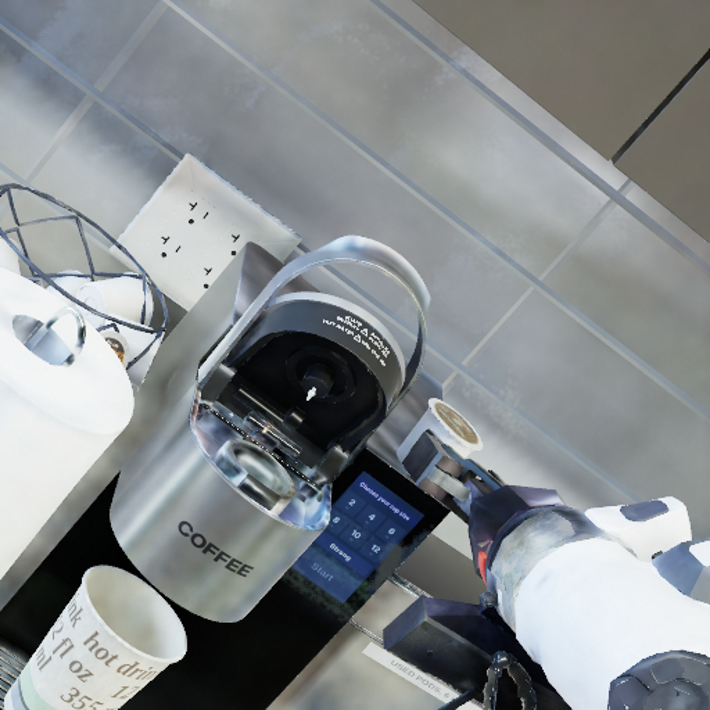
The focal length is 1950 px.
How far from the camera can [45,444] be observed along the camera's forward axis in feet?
3.617

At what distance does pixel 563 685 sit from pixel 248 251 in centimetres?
53.7

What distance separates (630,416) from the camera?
175.8cm

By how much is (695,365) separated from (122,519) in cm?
64.2

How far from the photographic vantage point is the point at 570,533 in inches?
46.28

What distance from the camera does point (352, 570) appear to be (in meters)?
1.410

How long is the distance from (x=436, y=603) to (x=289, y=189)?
55.5 cm

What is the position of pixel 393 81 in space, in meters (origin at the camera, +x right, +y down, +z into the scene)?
(0.032, -0.230, 1.635)

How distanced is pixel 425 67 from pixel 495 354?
0.269 metres

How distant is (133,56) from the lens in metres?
1.626

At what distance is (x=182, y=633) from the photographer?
1.366 metres

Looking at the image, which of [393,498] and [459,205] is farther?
[459,205]

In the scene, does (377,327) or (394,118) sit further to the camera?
(394,118)

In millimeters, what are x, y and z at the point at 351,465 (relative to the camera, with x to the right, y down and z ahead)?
(-2, 78, 1378)

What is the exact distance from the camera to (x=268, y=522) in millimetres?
1265

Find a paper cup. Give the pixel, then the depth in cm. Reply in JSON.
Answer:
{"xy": [122, 645], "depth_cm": 130.2}

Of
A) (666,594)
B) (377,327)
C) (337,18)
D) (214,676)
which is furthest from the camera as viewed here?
(337,18)

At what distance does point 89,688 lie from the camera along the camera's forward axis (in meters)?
1.324
